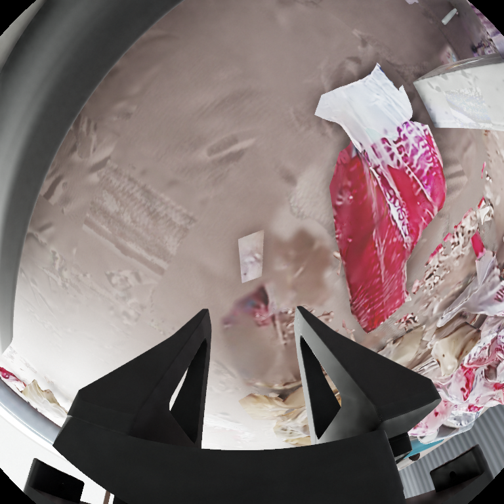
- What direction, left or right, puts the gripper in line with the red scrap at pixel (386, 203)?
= right
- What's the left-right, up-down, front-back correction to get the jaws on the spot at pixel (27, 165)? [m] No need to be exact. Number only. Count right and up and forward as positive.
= [-0.13, +0.09, +0.01]
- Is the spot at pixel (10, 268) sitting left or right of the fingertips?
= left
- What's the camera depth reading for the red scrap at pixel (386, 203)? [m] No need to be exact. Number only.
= 0.15
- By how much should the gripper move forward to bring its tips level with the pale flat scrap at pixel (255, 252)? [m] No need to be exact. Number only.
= 0.07
